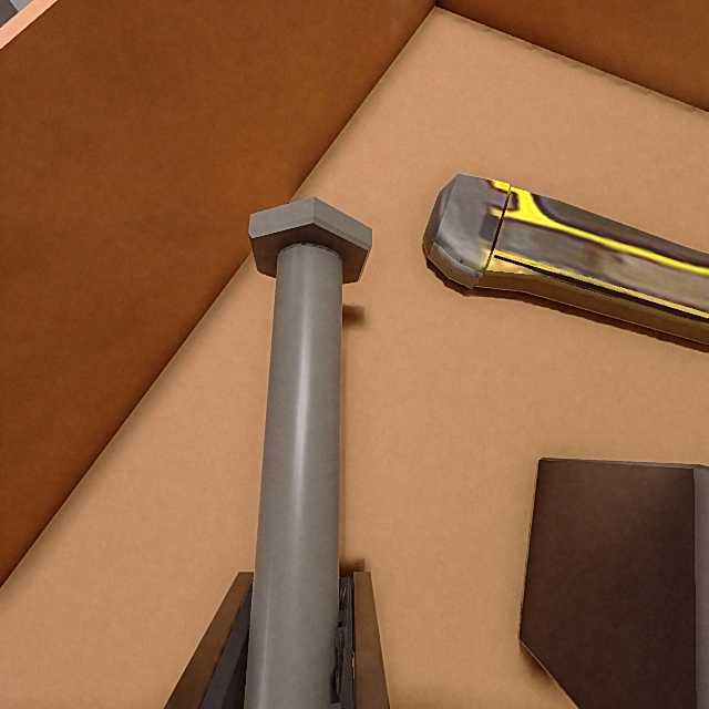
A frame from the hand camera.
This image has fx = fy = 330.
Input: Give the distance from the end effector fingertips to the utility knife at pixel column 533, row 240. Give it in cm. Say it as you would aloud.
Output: Thirteen centimetres
